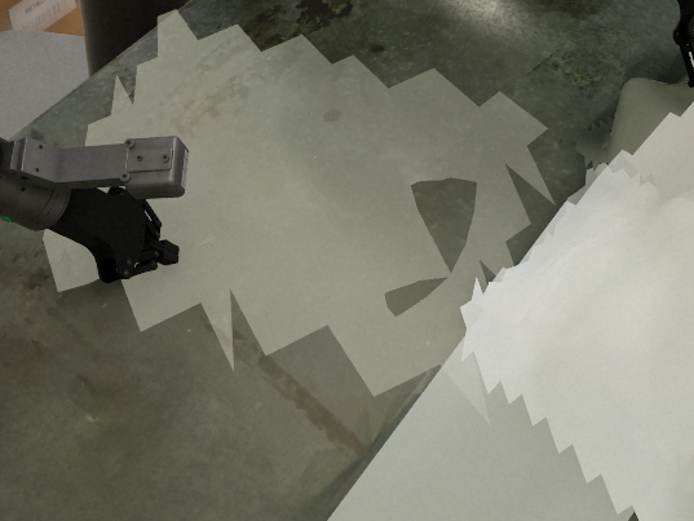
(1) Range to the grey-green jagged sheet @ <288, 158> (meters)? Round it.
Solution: 1.4 meters
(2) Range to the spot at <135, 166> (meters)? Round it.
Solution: 1.1 meters
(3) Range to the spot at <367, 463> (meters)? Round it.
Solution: 1.2 meters
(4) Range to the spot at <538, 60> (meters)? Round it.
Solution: 1.5 meters
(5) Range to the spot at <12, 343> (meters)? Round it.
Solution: 1.3 meters
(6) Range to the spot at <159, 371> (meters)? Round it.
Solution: 1.2 meters
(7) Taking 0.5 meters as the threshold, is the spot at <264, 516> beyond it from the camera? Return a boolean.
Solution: True
